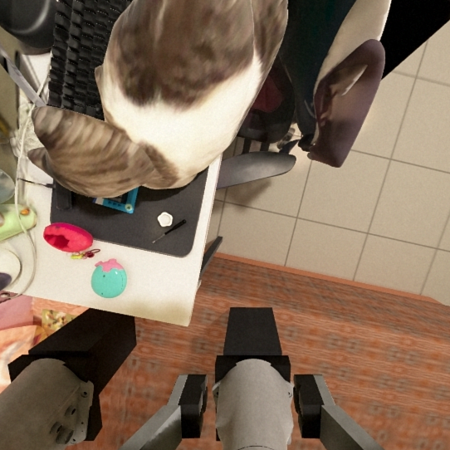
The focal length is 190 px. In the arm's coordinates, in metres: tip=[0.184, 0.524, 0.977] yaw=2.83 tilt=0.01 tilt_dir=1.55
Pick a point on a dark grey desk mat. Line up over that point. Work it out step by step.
Dark grey desk mat: at (183, 206)
Where the gripper would land: (247, 214)
Error right in the image ~ -0.135 m
Error up in the image ~ 0.083 m
Image right, in the arm's axes = (cos(yaw), sin(yaw)) = (cos(2.83), sin(2.83)) = (-0.952, 0.307)
Image up, in the arm's axes = (-sin(yaw), cos(yaw)) = (-0.307, -0.952)
Move = error right * image right + error up * image up = -0.135 * (-0.952, 0.307) + 0.083 * (-0.307, -0.952) = (0.103, -0.120) m
Target = tip + move = (0.184, 0.524) + (0.103, -0.120) = (0.287, 0.404) m
Length of the move = sqrt(0.103**2 + (-0.120)**2) = 0.158 m
Lined up already (within 0.02 m)? 0.158 >= 0.02, so no
